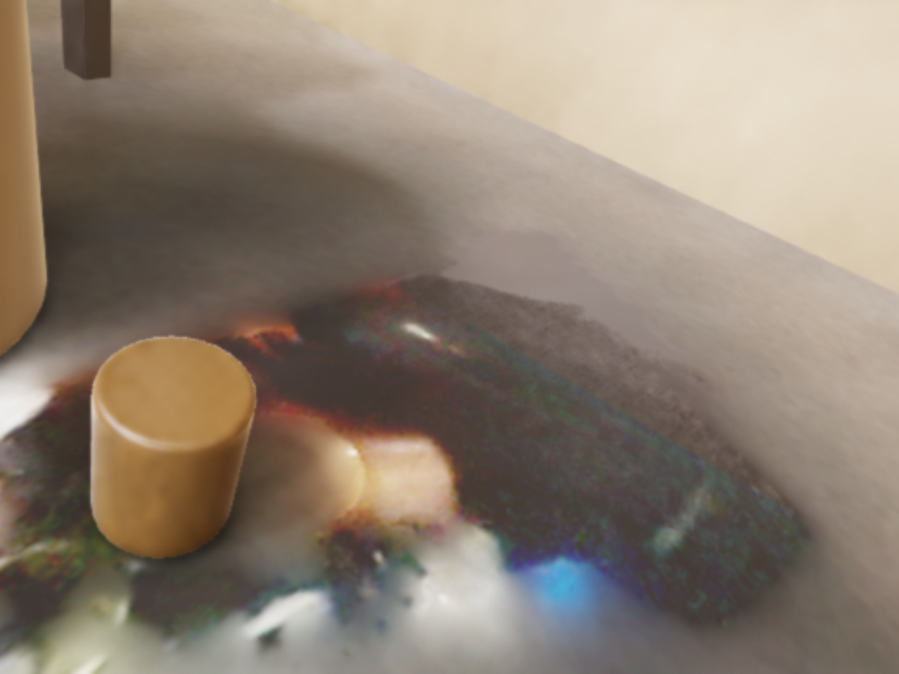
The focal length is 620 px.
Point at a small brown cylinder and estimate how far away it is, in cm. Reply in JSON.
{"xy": [174, 412], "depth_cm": 31.9}
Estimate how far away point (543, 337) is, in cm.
67.4
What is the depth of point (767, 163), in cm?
113.7
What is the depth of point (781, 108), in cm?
109.2
